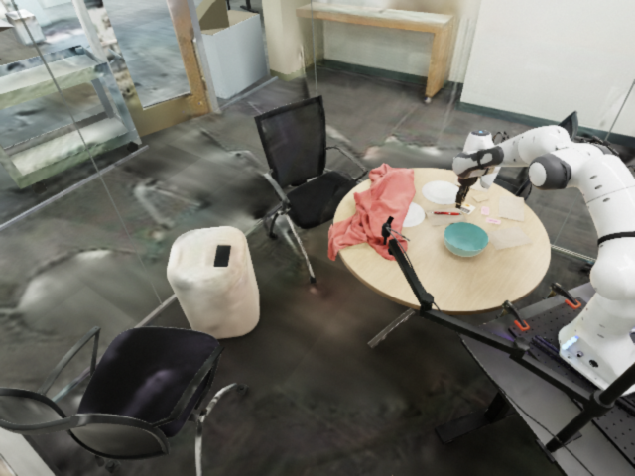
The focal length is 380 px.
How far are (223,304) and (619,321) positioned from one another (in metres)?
1.578

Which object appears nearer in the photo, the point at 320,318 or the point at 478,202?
the point at 478,202

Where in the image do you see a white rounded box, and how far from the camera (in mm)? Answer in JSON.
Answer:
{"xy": [227, 282], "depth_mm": 1819}

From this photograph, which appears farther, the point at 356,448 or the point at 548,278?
the point at 548,278

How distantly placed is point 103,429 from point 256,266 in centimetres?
146.1

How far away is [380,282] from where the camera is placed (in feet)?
4.819

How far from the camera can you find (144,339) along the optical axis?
1596 millimetres

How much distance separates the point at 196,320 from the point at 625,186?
184.3cm

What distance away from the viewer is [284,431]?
177.0 centimetres

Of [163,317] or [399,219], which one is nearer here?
[399,219]

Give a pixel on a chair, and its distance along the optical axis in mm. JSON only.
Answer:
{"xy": [139, 402], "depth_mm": 1422}

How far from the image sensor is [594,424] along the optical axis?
1.003 m

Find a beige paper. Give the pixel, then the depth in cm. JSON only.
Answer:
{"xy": [435, 219], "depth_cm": 170.8}

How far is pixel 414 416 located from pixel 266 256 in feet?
4.422

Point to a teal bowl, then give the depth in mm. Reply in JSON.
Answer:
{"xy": [455, 240], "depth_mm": 1606}

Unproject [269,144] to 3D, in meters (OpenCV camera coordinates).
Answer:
(-0.282, -0.550, 2.217)

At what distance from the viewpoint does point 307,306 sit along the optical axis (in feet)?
7.469

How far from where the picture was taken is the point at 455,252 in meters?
1.509

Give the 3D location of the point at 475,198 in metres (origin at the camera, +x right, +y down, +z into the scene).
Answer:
(0.753, -0.187, 1.801)

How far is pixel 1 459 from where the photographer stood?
2.878ft

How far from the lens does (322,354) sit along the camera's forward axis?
2046 millimetres
